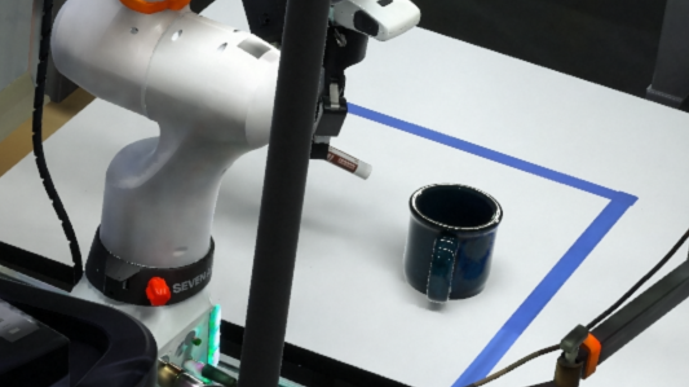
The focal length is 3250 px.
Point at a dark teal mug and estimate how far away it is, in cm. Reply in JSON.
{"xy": [455, 265], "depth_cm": 356.8}
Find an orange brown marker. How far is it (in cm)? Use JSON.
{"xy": [344, 161], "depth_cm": 358.8}
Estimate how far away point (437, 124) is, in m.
3.94
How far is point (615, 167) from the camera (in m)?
3.90
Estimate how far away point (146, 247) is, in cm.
313.8
